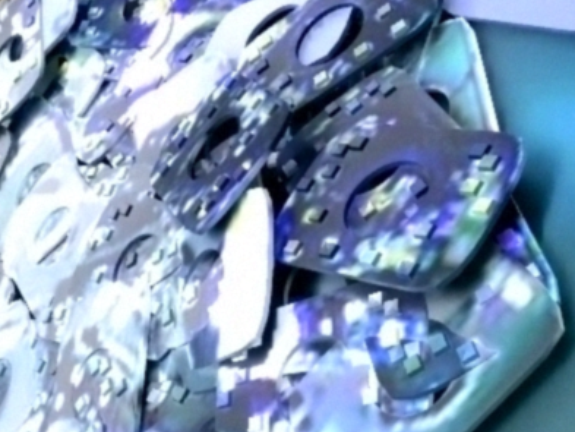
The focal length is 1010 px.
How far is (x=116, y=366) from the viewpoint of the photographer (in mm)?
273

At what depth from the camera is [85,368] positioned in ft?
0.933

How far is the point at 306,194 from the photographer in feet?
0.819

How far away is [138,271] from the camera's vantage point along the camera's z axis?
0.288 m

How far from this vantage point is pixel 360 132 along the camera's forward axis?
253 millimetres

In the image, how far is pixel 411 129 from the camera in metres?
0.242

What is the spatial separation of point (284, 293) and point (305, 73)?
0.223 feet

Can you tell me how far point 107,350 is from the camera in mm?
279

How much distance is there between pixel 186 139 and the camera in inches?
11.67

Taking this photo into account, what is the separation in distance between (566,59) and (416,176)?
4.3cm

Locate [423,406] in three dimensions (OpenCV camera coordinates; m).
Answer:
(0.027, 0.039, 0.205)

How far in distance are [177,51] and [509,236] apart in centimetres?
16.9

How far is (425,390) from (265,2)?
0.532ft

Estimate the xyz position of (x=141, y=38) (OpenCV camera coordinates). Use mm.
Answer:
(-52, -62, 358)

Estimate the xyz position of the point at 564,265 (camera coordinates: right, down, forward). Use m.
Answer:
(0.055, 0.010, 0.207)

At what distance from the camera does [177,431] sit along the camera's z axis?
0.249 m
